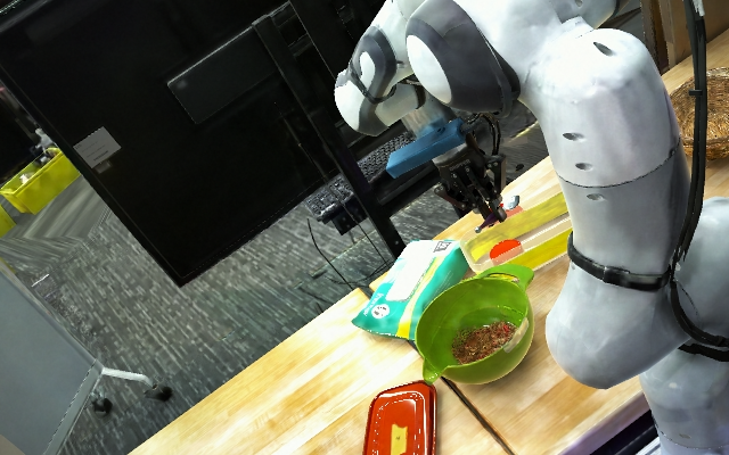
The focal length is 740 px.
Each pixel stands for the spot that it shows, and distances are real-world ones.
**Question:** dist the point at [317, 344] to the point at [566, 11]?
**Answer:** 0.941 m

**Question:** In terms of distance from the camera, does the green bowl at [472, 299] exceed the point at [604, 328]? Write 1 for yes and 0 for no.
**Answer:** 1

**Question:** distance from the point at [373, 96] to the green bowl at [472, 299]?
**Answer:** 0.450 m

